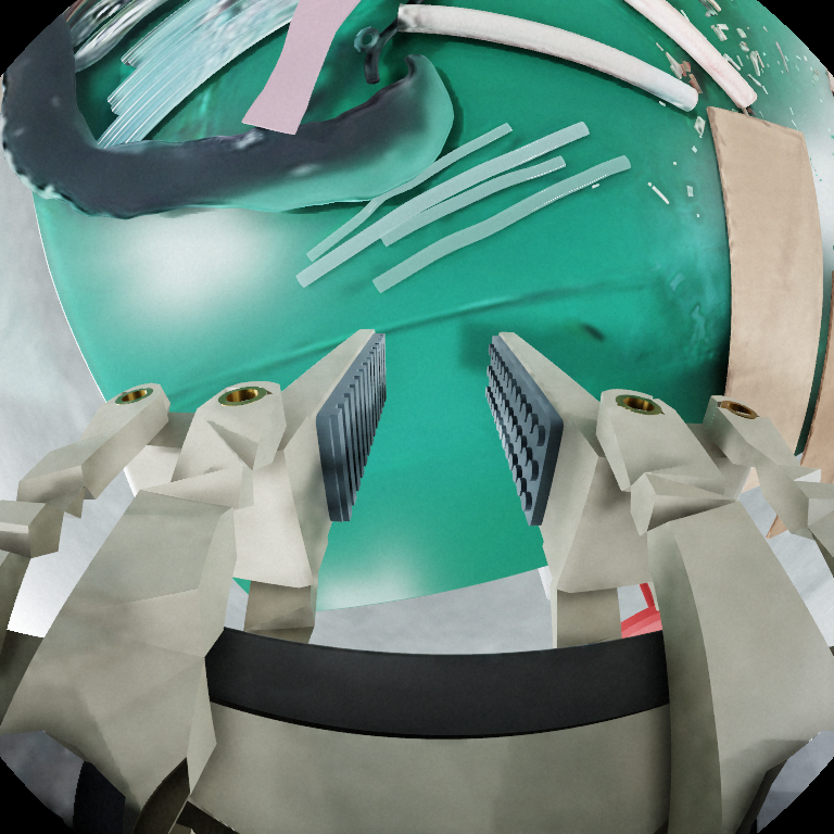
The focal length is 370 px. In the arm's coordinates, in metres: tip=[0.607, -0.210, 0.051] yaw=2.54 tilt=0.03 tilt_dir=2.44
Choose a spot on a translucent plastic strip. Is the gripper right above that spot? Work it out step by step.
Translucent plastic strip: pixel (442, 206)
Spot straight below the gripper: (431, 331)
Gap right in the image: about 0.004 m
Gap up in the image: about 0.049 m
Image right, in the arm's axes = (cos(yaw), sin(yaw)) = (cos(2.54), sin(2.54)) = (-0.824, 0.566)
Image up, in the arm's axes = (-sin(yaw), cos(yaw)) = (-0.566, -0.824)
Move = gap right * image right + gap up * image up = 0.004 * (-0.824, 0.566) + 0.049 * (-0.566, -0.824) = (-0.031, -0.038) m
Target = tip + move = (0.607, -0.210) + (-0.031, -0.038) = (0.576, -0.248) m
Length of the move = sqrt((-0.031)^2 + (-0.038)^2) = 0.049 m
Lined up (within 0.02 m)? 0.049 >= 0.02, so no
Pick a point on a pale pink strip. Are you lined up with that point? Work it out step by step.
Pale pink strip: pixel (281, 113)
Spot straight below the gripper: (431, 331)
Gap right in the image: about -0.046 m
Gap up in the image: about 0.079 m
Image right, in the arm's axes = (cos(yaw), sin(yaw)) = (cos(2.54), sin(2.54)) = (-0.824, 0.566)
Image up, in the arm's axes = (-sin(yaw), cos(yaw)) = (-0.566, -0.824)
Move = gap right * image right + gap up * image up = -0.046 * (-0.824, 0.566) + 0.079 * (-0.566, -0.824) = (-0.007, -0.091) m
Target = tip + move = (0.607, -0.210) + (-0.007, -0.091) = (0.600, -0.301) m
Length of the move = sqrt((-0.007)^2 + (-0.091)^2) = 0.091 m
Lined up (within 0.02 m)? 0.091 >= 0.02, so no
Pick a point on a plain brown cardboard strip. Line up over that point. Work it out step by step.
Plain brown cardboard strip: pixel (788, 258)
Spot straight below the gripper: (431, 331)
Gap right in the image: about 0.189 m
Gap up in the image: about 0.059 m
Image right, in the arm's axes = (cos(yaw), sin(yaw)) = (cos(2.54), sin(2.54)) = (-0.824, 0.566)
Image up, in the arm's axes = (-sin(yaw), cos(yaw)) = (-0.566, -0.824)
Move = gap right * image right + gap up * image up = 0.189 * (-0.824, 0.566) + 0.059 * (-0.566, -0.824) = (-0.189, 0.058) m
Target = tip + move = (0.607, -0.210) + (-0.189, 0.058) = (0.418, -0.152) m
Length of the move = sqrt((-0.189)^2 + 0.058^2) = 0.198 m
Lined up already (within 0.02 m)? 0.198 >= 0.02, so no
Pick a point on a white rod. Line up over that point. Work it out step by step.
White rod: pixel (527, 36)
Spot straight below the gripper: (431, 331)
Gap right in the image: about 0.035 m
Gap up in the image: about 0.124 m
Image right, in the arm's axes = (cos(yaw), sin(yaw)) = (cos(2.54), sin(2.54)) = (-0.824, 0.566)
Image up, in the arm's axes = (-sin(yaw), cos(yaw)) = (-0.566, -0.824)
Move = gap right * image right + gap up * image up = 0.035 * (-0.824, 0.566) + 0.124 * (-0.566, -0.824) = (-0.099, -0.082) m
Target = tip + move = (0.607, -0.210) + (-0.099, -0.082) = (0.508, -0.292) m
Length of the move = sqrt((-0.099)^2 + (-0.082)^2) = 0.129 m
Lined up already (within 0.02 m)? 0.129 >= 0.02, so no
